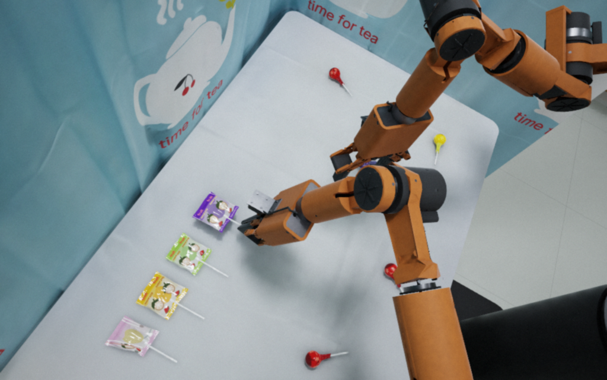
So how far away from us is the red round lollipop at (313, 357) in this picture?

~0.672 m

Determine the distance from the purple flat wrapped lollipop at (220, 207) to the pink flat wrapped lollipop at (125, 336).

~0.250 m

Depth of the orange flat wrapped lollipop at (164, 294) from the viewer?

~0.678 m

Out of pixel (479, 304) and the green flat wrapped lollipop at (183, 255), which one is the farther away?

pixel (479, 304)

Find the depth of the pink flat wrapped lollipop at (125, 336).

~0.639 m

